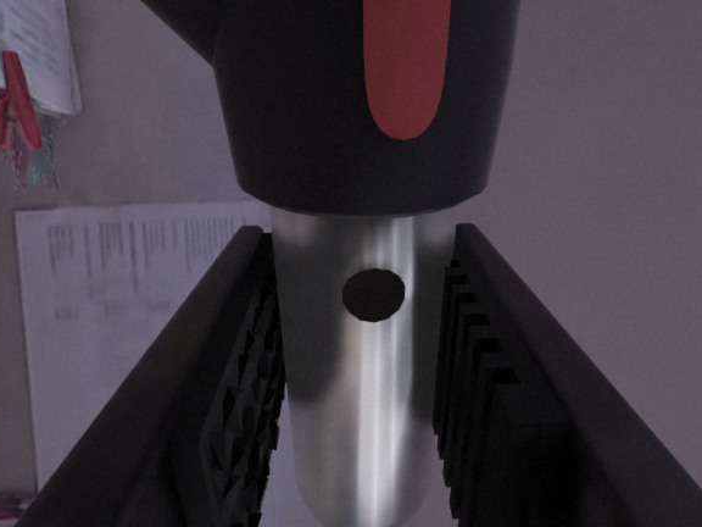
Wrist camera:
How long would a straight line from pixel <410, 53> to pixel <269, 140> be?
(A) 14 mm
(B) 29 mm
(A) 14 mm
Which is at less depth: pixel <207, 480> or pixel <311, 395>?
(A) pixel <207, 480>
(B) pixel <311, 395>
(A) pixel <207, 480>
what is the distance from camera to pixel <479, 240> minus the distance to pixel <352, 31>
Use millimetres.
25 mm
depth from camera for pixel <269, 140>
(A) 9 mm
(B) 40 mm
(C) 24 mm
(D) 14 mm
(B) 40 mm
What's the depth to pixel <234, 73>?
(A) 77 mm
(B) 21 mm
(C) 11 mm
(D) 40 mm
(D) 40 mm
Has pixel <410, 53> got more than 10 mm of space between it and the camera?
(A) No
(B) Yes
(B) Yes
